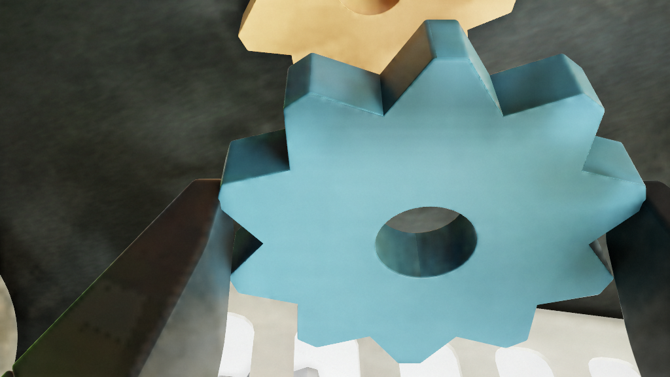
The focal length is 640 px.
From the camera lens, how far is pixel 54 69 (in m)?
0.136

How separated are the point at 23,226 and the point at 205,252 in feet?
0.390

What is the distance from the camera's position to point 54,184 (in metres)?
0.157

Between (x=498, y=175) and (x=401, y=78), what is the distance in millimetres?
16

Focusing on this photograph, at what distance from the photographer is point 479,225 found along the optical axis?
7.9cm

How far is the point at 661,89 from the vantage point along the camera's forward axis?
0.457 feet

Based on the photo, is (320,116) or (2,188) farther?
(2,188)

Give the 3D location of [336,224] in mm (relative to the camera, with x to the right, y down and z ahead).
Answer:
(0, 4, 79)

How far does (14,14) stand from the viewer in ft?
0.418

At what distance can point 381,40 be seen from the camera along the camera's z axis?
12.1 centimetres

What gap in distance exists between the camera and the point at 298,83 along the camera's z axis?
0.228 feet

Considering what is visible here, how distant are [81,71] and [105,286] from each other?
0.088 m

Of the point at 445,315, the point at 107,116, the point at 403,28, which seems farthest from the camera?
the point at 107,116

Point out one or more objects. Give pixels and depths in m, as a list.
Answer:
- light blue gear (417, 133): 0.070 m

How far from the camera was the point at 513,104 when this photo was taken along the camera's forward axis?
69 mm

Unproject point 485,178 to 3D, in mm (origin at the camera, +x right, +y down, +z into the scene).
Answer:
(17, -1, 74)

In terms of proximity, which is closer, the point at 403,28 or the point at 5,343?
the point at 403,28

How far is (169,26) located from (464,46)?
81 mm
